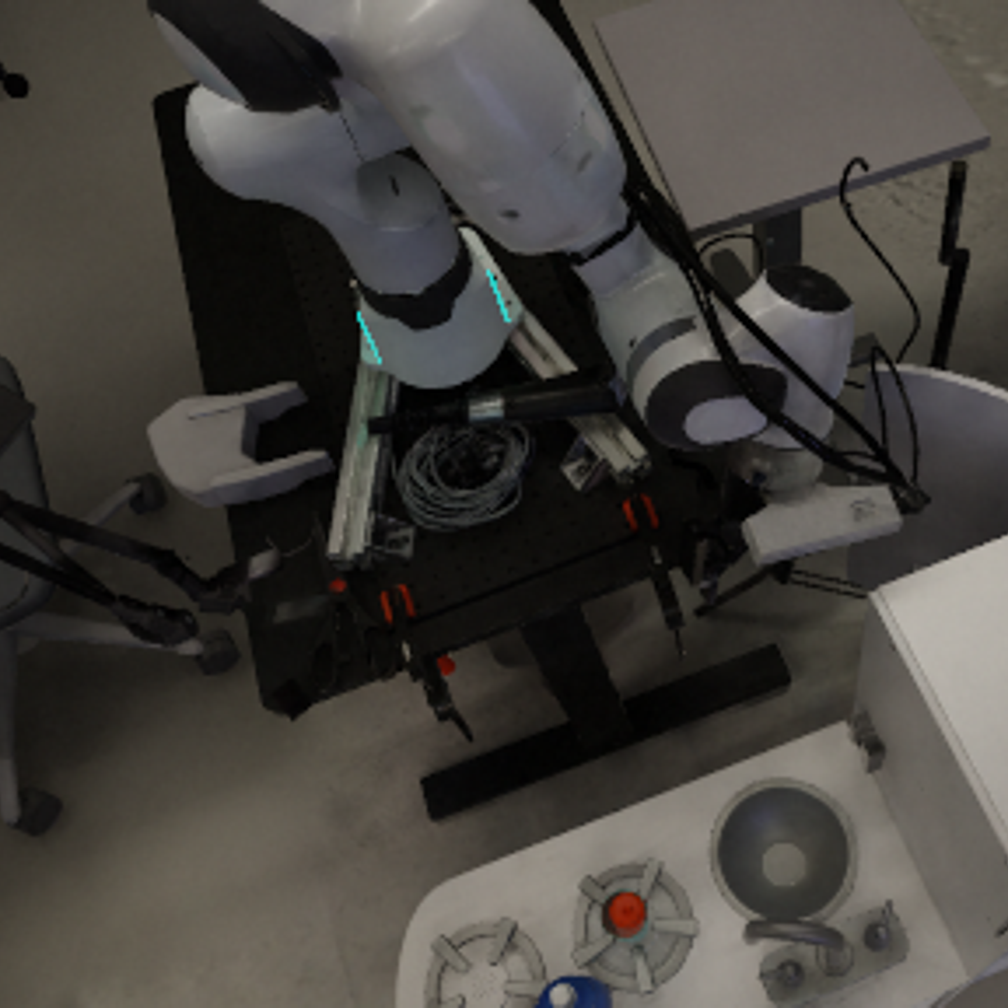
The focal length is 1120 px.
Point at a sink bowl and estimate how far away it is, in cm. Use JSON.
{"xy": [799, 848], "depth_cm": 130.2}
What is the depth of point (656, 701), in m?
1.775
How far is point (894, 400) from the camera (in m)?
1.087
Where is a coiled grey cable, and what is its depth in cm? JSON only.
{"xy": [414, 456], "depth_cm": 120.2}
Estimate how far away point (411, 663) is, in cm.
107.8
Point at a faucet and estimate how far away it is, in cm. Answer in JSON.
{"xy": [754, 936], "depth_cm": 107.1}
